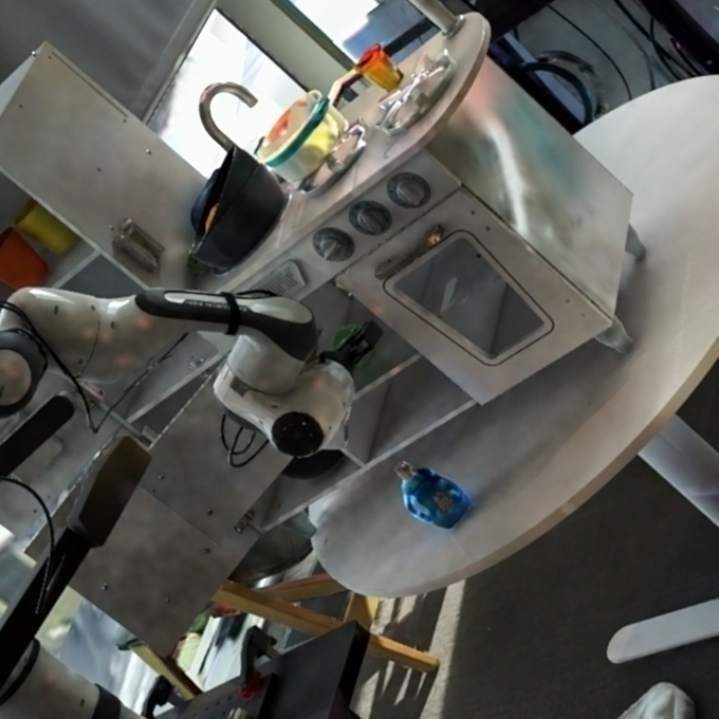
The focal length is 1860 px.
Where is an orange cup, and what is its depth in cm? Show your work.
Location: (17, 263)
Edges: (0, 279), (32, 247)
Apparent size = √((32 - 0)² + (279 - 247)²) = 45 px
Actual size ≈ 6.9 cm
Depth = focal length · actual size / apparent size = 1860 · 6.9 / 45 = 285.2 cm
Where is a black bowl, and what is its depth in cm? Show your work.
Location: (252, 224)
Edges: (213, 266), (277, 180)
Apparent size = √((277 - 213)² + (266 - 180)²) = 107 px
Actual size ≈ 15.3 cm
Depth = focal length · actual size / apparent size = 1860 · 15.3 / 107 = 266.0 cm
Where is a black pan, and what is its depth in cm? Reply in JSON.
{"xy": [223, 196], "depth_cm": 260.6}
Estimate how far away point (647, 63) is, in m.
4.12
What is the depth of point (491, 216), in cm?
245.5
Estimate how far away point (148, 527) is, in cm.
292.8
